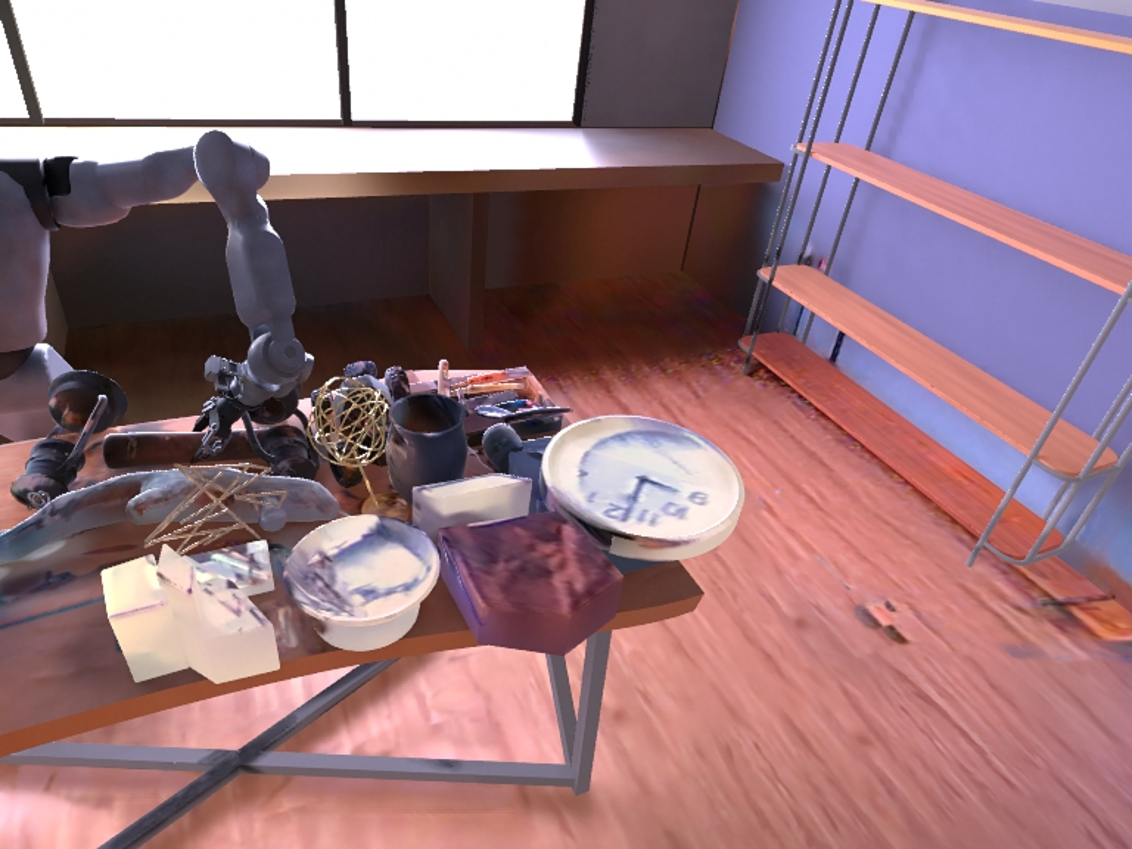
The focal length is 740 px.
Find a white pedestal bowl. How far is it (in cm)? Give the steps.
Position in the image: (347, 566)
Edges: (311, 619), (422, 532)
Apparent size = √((422 - 311)² + (619 - 532)²) = 141 px
Physical size ≈ 23.1 cm
Distance = focal length × physical size / apparent size = 740 × 23.1 / 141 = 121.2 cm
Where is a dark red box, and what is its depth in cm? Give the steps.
Position in the image: (549, 609)
Edges: (454, 598), (621, 574)
Apparent size = √((621 - 454)² + (598 - 574)²) = 169 px
Physical size ≈ 27.9 cm
Distance = focal length × physical size / apparent size = 740 × 27.9 / 169 = 122.2 cm
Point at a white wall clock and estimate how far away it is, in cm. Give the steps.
Position in the image: (633, 476)
Edges: (541, 463), (739, 512)
Apparent size = √((739 - 541)² + (512 - 463)²) = 204 px
Physical size ≈ 37.2 cm
Distance = focal length × physical size / apparent size = 740 × 37.2 / 204 = 134.9 cm
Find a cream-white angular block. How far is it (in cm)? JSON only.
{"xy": [156, 606], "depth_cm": 98.3}
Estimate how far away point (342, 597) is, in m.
1.124
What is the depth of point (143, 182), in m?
1.324
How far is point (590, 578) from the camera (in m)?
1.184
